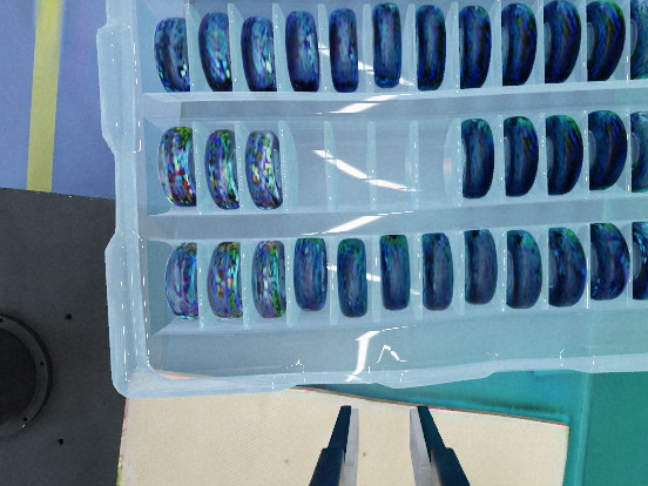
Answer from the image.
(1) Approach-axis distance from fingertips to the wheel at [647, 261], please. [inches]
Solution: 2.0 in or so.
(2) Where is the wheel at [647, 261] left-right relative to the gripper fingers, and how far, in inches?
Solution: Roughly 5.4 in to the right.
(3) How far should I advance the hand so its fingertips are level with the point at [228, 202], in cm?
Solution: Approx. 5.8 cm.
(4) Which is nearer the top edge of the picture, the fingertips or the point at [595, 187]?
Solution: The point at [595, 187] is closer to the top edge than the fingertips.
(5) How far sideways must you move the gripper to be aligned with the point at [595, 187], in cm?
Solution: Looks like 11.6 cm to the right.
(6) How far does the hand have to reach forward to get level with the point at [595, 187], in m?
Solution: The point at [595, 187]: 0.064 m.
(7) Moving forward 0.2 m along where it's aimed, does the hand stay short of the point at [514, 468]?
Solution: nope
